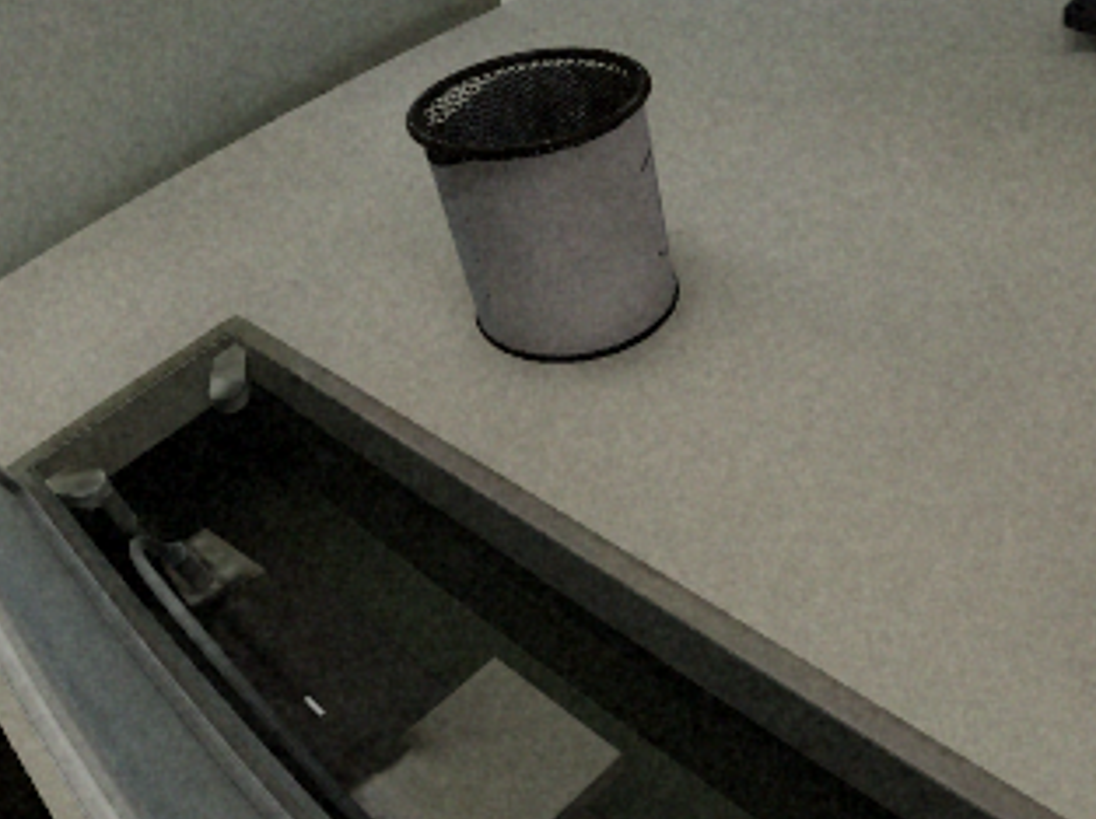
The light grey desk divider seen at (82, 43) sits 56.4 cm from the camera.
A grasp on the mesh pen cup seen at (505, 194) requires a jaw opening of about 8.0 cm.
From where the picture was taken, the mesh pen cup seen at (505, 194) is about 34.0 cm away.
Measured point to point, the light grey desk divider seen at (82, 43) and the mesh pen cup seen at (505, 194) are 35.7 cm apart.
